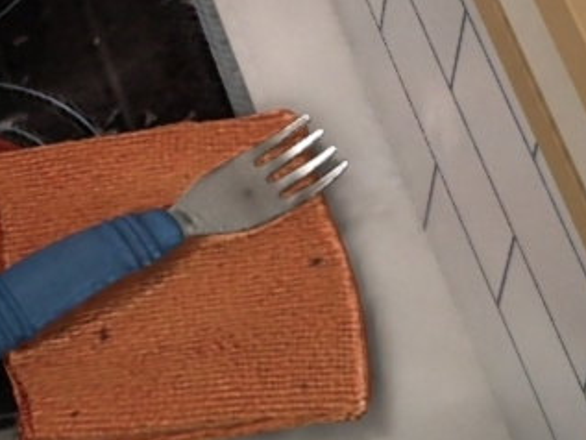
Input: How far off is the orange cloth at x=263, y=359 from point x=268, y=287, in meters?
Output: About 0.025 meters
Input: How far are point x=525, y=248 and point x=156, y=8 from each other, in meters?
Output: About 0.179 meters
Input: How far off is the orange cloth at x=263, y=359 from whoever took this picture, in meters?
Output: About 0.744 meters
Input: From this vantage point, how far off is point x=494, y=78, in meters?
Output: About 0.686 meters
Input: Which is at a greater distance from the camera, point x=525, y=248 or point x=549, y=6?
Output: Point x=525, y=248
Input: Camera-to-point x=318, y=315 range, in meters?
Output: About 0.754 meters
